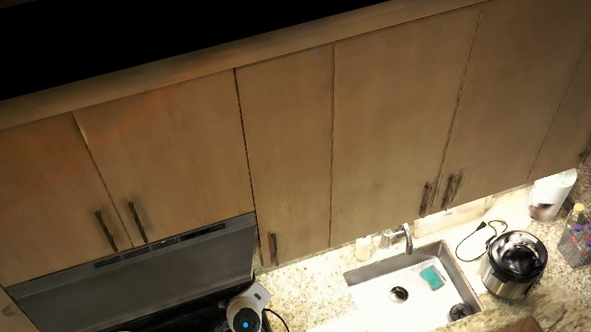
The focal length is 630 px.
the pressure cooker located at <513, 251> distance to camera: 2.7 meters
farther object (the cabinet door located at <397, 68> | point <402, 182>): point <402, 182>
range the pressure cooker located at <513, 251> to the cabinet door located at <397, 68>: 1.3 meters
distance from point <583, 101> to point <402, 182>: 0.7 meters
